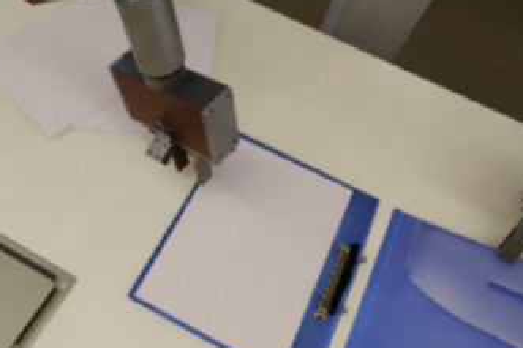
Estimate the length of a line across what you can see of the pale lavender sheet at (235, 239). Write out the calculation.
Actual size ≈ 20.8 cm
Edge pixels: (184, 212), (315, 282)
Size in pixels = √((315 − 184)² + (282 − 212)²) = 149 px
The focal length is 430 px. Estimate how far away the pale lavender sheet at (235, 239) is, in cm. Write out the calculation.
Depth = focal length × actual size ÷ size in pixels = 430 × 20.8 ÷ 149 = 60.0 cm
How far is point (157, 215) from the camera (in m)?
0.614
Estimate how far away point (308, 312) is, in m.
0.572
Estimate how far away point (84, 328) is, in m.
0.542
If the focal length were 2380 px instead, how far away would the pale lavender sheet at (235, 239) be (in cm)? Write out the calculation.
Depth = focal length × actual size ÷ size in pixels = 2380 × 20.8 ÷ 149 = 332.2 cm
